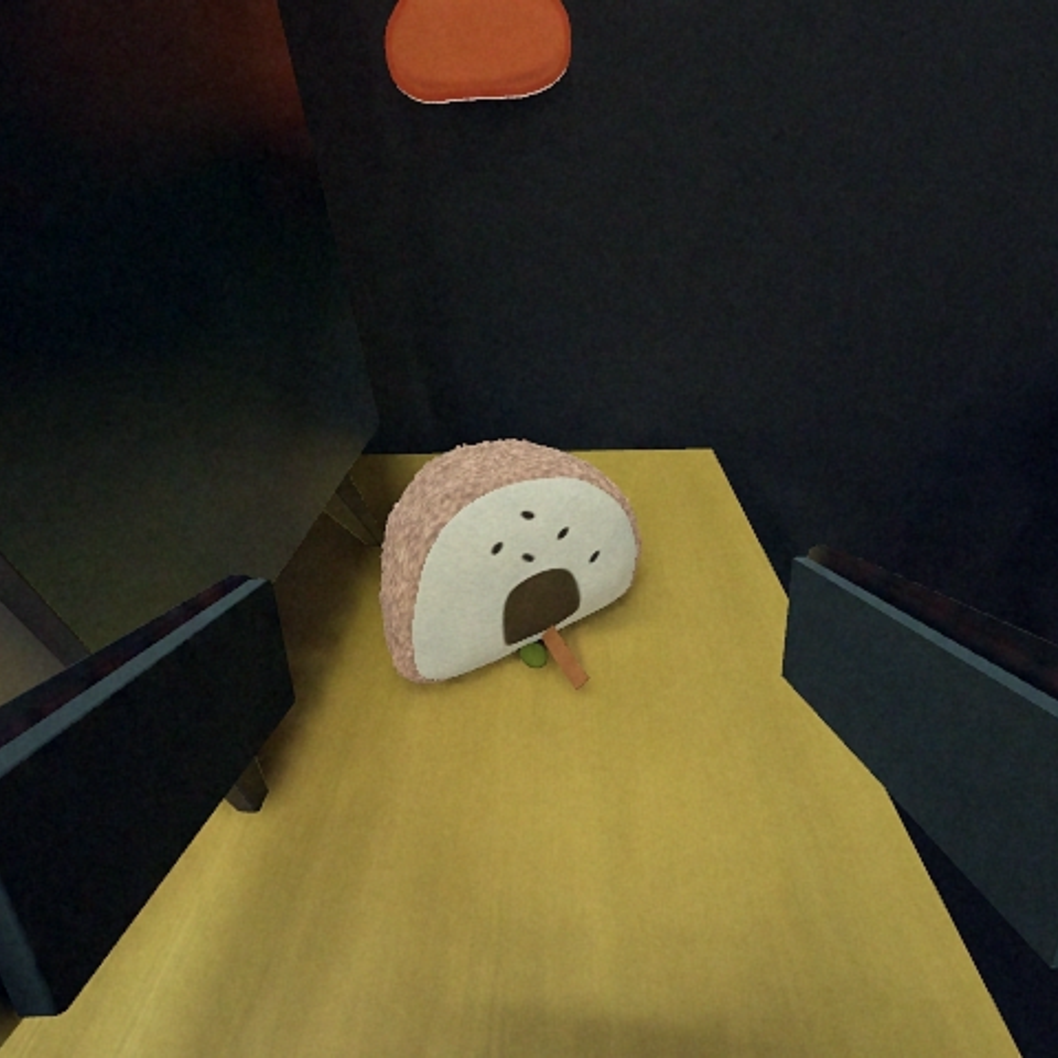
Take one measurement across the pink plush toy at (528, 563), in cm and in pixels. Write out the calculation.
Real size ≈ 20.2 cm
Edge pixels: (381, 557), (636, 568)
Apparent size = √((636 − 381)² + (568 − 557)²) = 255 px
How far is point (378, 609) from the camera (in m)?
0.436
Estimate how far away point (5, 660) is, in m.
0.177
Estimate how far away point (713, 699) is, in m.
0.350
